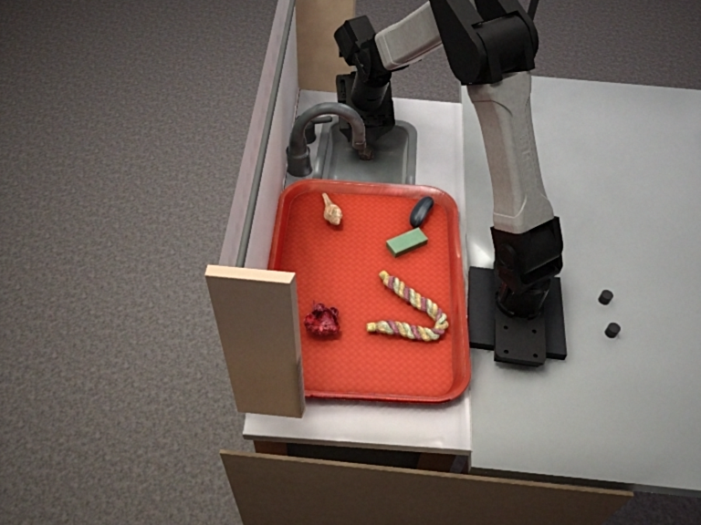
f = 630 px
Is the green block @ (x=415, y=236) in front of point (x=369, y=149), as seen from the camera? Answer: Yes
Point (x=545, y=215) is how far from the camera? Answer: That's 82.2 cm.
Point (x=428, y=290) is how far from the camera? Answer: Point (x=428, y=290) sits about 96.6 cm away.
